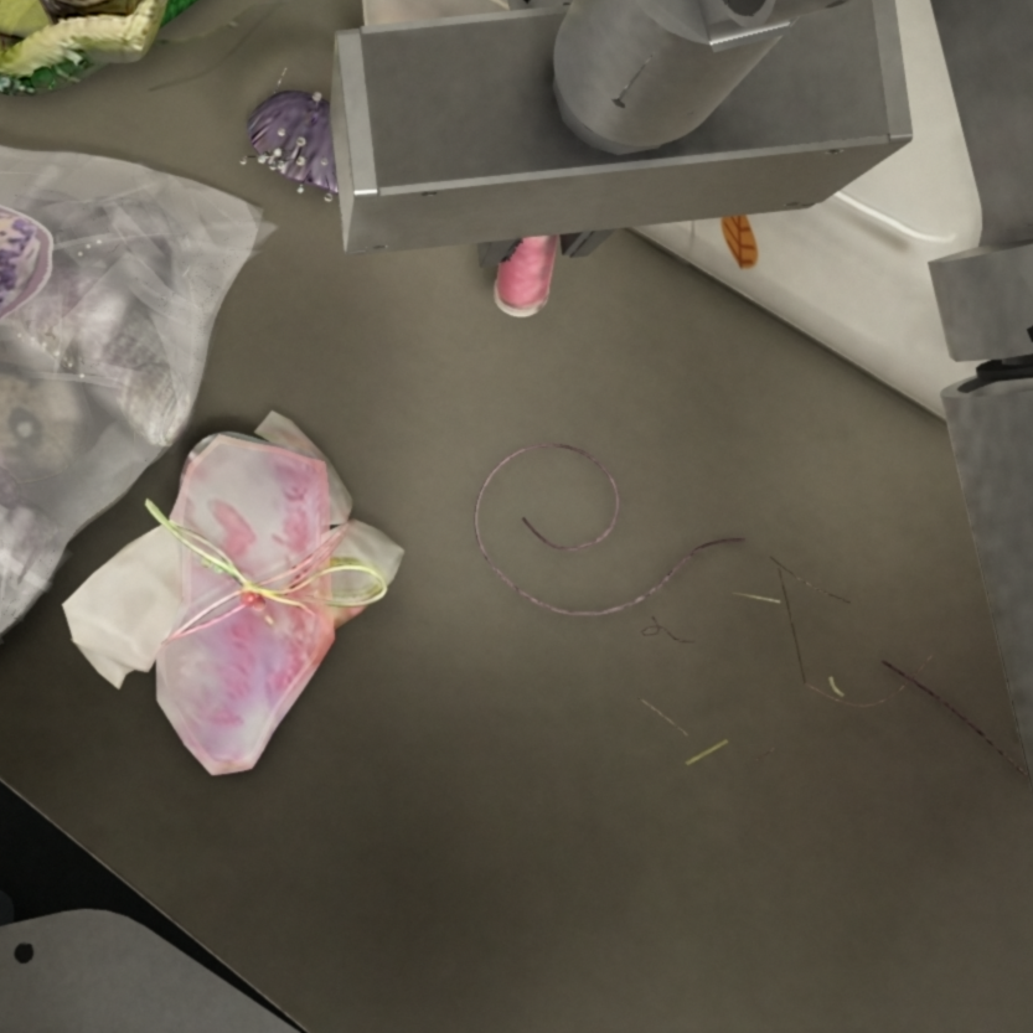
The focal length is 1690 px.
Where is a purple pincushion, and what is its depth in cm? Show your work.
Location: (298, 149)
Opposite edges: (283, 176), (323, 99)
Size in the image = √((323 - 283)² + (176 - 99)²) = 87 px
Physical size ≈ 3.6 cm
Distance from the camera = focal length · physical size / size in the image = 1690 · 3.6 / 87 = 69.9 cm
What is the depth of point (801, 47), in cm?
42.8
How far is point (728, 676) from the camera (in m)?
0.604
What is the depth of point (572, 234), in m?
0.575
